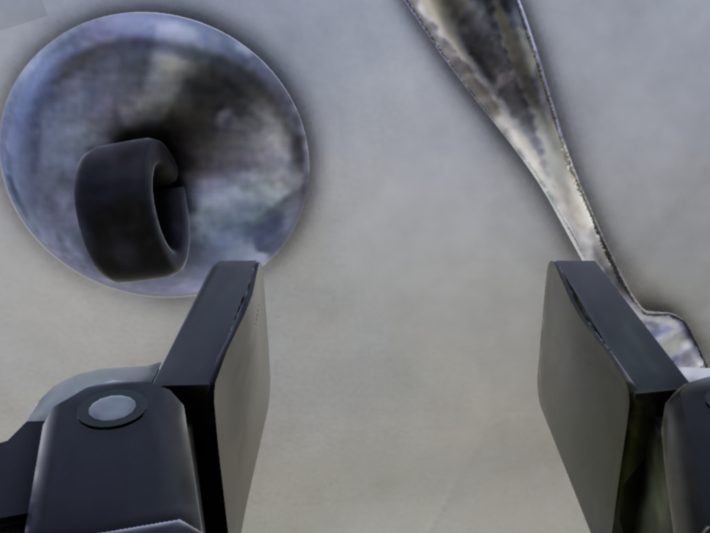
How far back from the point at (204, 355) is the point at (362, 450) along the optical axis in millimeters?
Estimated 185 millimeters.
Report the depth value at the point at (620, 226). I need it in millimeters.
I'd say 233 millimeters.
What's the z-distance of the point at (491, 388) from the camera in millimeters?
The camera is 260 millimeters from the point at (491, 388).
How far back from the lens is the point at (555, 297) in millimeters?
About 109 millimeters.
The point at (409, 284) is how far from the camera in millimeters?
Somewhere near 241 millimeters.
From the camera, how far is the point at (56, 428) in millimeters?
It's roughly 68 millimeters from the lens.
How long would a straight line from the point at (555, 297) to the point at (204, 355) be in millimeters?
About 48 millimeters.
